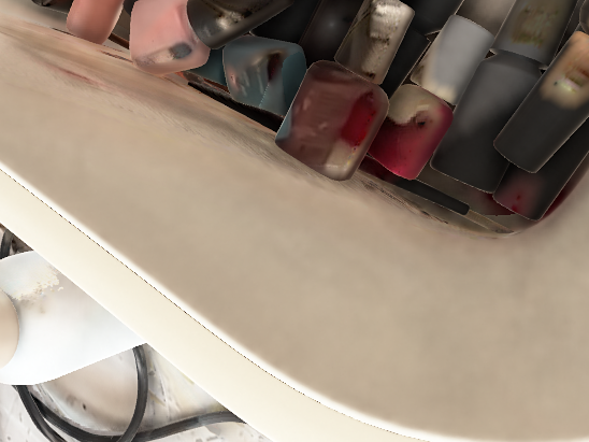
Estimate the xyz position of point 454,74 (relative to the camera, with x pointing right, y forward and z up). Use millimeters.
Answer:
(50, 175, 46)

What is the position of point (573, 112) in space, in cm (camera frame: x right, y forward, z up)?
(7.4, 15.0, 2.9)

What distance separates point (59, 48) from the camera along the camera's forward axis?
7.52 inches

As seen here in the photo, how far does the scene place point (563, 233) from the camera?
0.495 feet

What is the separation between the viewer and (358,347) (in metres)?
0.10

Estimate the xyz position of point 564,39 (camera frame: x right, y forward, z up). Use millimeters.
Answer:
(87, 180, 59)

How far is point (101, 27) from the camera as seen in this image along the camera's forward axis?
216 mm

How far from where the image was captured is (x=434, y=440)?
0.08 meters

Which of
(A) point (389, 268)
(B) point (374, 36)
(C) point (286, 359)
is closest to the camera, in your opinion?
(C) point (286, 359)

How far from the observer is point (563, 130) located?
15.4 centimetres

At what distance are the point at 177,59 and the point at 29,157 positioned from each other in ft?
0.34

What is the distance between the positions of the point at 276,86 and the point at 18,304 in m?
0.11

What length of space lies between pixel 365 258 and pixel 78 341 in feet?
0.33

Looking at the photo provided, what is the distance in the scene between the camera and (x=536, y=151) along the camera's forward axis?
15.7 centimetres

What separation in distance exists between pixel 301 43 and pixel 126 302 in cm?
13.5

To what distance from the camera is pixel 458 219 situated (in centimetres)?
19.6

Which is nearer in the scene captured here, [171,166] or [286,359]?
[286,359]

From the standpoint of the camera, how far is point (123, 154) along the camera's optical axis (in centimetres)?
13.2

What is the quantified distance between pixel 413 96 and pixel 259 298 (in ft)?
0.35

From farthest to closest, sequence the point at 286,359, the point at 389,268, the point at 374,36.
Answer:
the point at 374,36 > the point at 389,268 > the point at 286,359

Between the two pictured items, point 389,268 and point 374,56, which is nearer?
point 389,268

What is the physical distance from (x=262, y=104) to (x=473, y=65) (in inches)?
2.89
